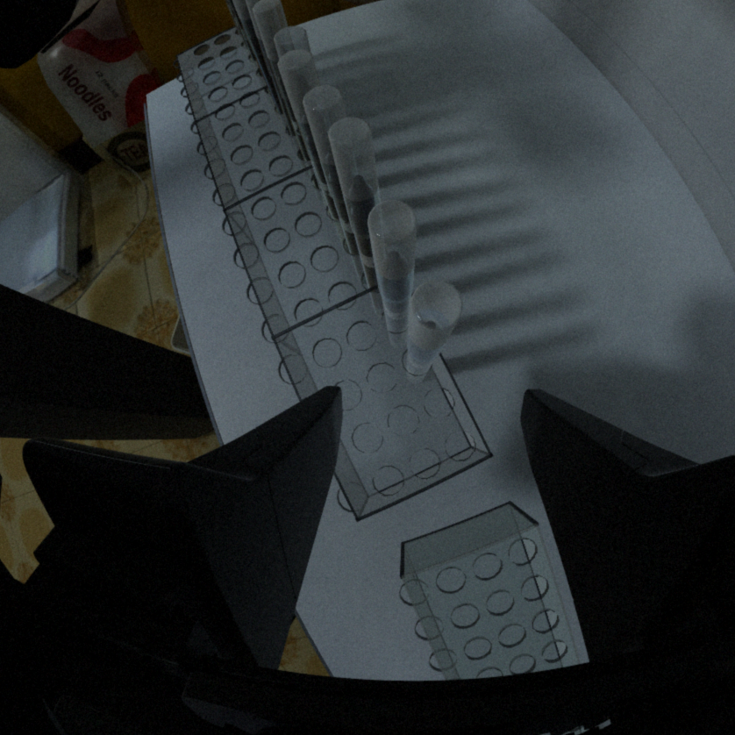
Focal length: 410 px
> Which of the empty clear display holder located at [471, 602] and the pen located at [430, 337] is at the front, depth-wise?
The pen, I think.
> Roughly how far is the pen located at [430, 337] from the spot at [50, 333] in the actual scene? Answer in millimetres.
Estimated: 535 millimetres.
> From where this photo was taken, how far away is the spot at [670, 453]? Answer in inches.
I'd say 2.4 inches.
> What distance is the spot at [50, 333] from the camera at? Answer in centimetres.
About 41.2 centimetres from the camera.
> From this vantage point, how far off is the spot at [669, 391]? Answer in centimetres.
Approximately 19.0 centimetres.
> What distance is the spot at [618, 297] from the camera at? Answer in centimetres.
It's roughly 20.0 centimetres from the lens.
